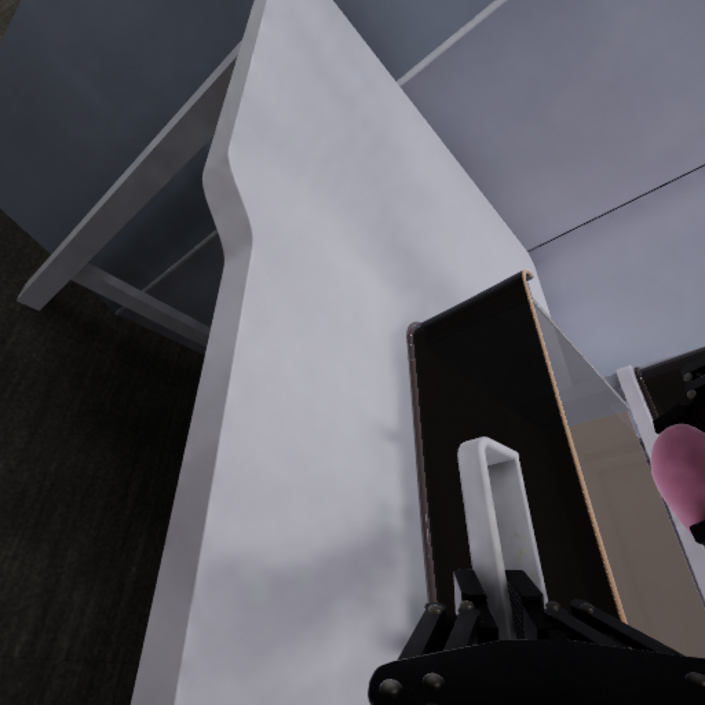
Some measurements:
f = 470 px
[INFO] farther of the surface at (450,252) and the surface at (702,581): surface at (450,252)
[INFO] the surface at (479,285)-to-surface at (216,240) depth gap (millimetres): 289
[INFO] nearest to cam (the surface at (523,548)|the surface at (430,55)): surface at (523,548)
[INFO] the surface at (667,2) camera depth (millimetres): 510
